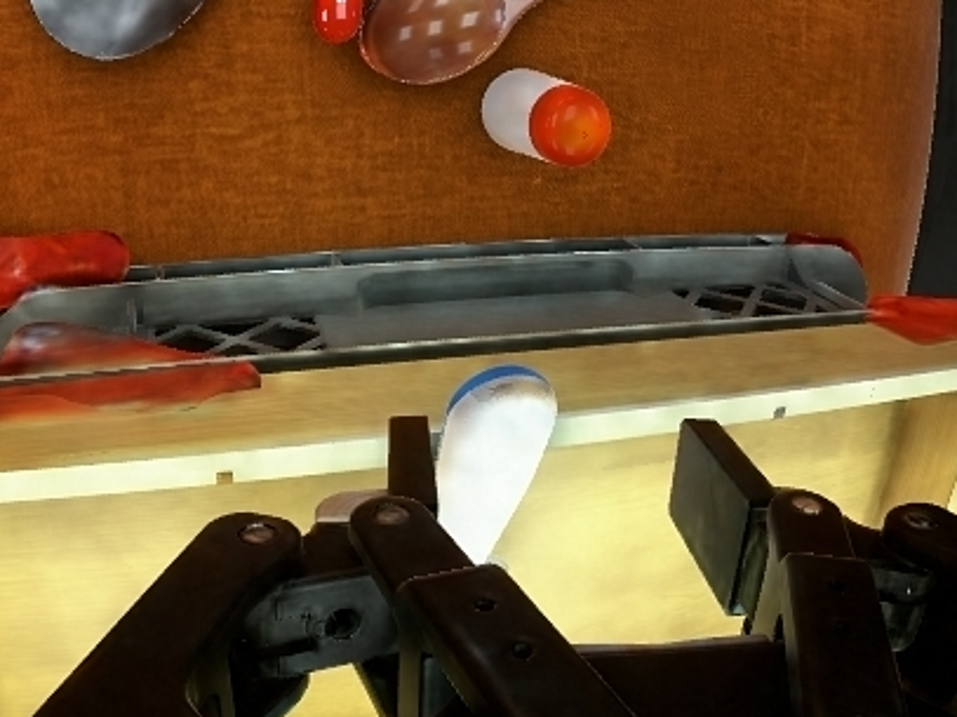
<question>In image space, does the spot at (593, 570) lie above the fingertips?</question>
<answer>No</answer>
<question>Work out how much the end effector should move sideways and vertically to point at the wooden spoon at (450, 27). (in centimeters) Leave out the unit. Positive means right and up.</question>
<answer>(-0.9, 9.4)</answer>
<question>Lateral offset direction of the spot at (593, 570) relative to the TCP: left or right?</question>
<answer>right</answer>
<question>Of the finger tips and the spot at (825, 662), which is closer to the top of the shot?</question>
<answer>The finger tips</answer>
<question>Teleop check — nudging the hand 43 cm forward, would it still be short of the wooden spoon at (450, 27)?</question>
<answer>No</answer>
